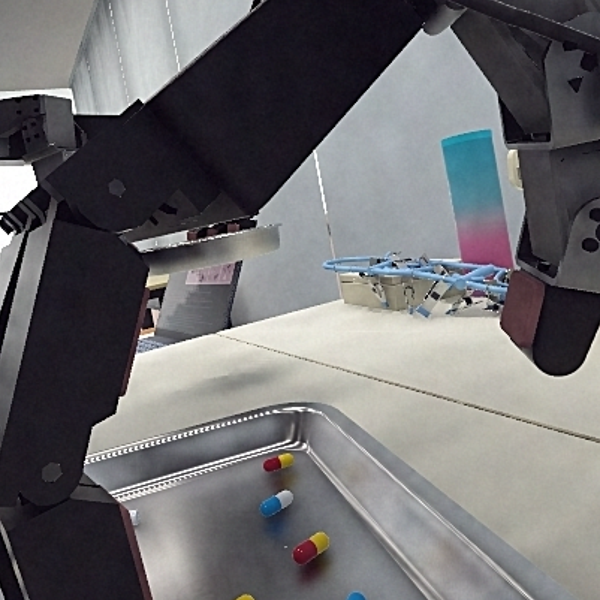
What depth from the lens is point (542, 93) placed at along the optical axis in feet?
0.472

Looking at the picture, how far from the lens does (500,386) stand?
1.392 feet

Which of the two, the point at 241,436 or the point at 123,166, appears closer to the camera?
the point at 123,166

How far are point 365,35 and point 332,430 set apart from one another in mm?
244

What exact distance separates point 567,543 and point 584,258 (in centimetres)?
14.1

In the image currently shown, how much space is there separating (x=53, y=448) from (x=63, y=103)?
0.382m

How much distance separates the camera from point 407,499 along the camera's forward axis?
0.253m

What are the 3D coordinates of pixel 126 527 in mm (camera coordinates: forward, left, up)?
(129, 39, -50)

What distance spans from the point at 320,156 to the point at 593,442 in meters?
1.780

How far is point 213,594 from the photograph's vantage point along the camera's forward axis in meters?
0.245

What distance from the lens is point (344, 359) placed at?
1.905ft

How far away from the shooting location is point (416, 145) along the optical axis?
155.1cm

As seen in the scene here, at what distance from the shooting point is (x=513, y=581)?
18.7cm

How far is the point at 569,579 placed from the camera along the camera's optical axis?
0.714ft

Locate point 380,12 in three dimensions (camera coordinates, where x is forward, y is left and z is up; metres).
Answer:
(0.161, -0.024, 0.087)

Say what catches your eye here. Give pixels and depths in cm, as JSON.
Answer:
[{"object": "blue pink tall cylinder", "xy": [476, 232], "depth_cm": 75.5}, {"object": "blue clothes hanger", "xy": [439, 288], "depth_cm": 69.7}]
